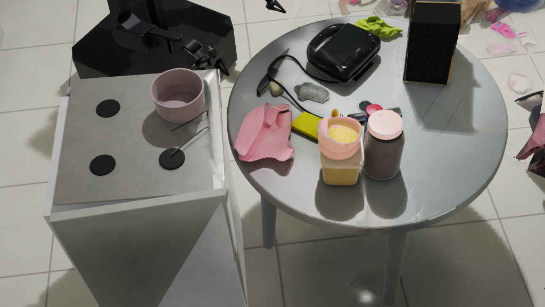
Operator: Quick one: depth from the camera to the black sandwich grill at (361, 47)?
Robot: 2.3 m
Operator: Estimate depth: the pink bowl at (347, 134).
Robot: 1.9 m
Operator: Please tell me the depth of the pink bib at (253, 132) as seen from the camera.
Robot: 2.1 m
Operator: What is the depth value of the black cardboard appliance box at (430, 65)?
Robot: 2.2 m
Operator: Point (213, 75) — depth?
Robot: 2.1 m
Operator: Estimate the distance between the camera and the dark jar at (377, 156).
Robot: 1.9 m
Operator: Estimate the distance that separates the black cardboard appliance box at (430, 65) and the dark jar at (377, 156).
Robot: 0.4 m
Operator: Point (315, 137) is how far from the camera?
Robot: 2.1 m
